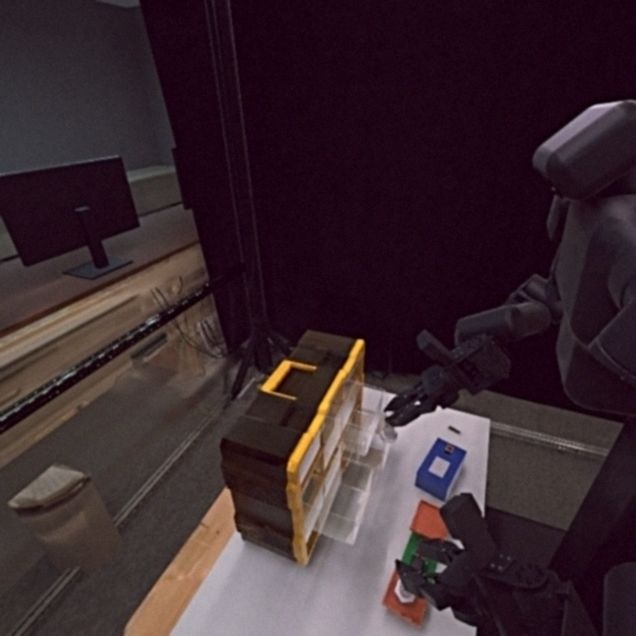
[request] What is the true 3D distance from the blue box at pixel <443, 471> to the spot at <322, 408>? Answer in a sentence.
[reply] In the real scene, the blue box at pixel <443, 471> and the spot at <322, 408> are separated by 0.39 metres, point to point.
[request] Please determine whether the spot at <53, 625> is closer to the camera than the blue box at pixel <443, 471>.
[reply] No.
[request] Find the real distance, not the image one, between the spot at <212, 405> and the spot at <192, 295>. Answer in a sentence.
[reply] Measured point to point, the spot at <212, 405> and the spot at <192, 295> are 0.73 metres apart.
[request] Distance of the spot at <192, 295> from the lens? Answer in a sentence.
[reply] The distance from the camera to the spot at <192, 295> is 1.62 metres.
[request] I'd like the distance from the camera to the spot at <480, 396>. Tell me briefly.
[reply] The depth of the spot at <480, 396> is 2.06 metres.
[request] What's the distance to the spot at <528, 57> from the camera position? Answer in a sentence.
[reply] The camera sees the spot at <528, 57> at a depth of 1.34 metres.
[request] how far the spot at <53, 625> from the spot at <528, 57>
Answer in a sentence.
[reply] The vector from the spot at <53, 625> to the spot at <528, 57> has a length of 2.52 metres.
